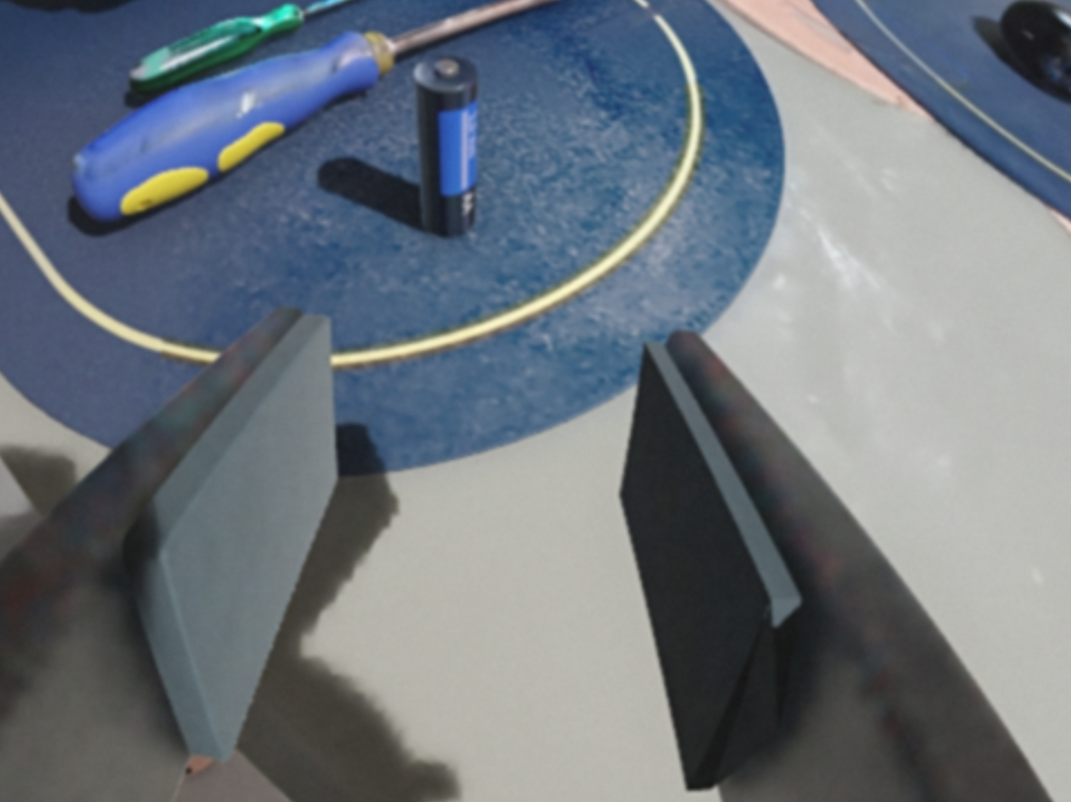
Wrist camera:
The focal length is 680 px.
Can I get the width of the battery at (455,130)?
1.3cm
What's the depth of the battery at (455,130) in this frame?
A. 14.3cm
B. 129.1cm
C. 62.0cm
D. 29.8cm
A.
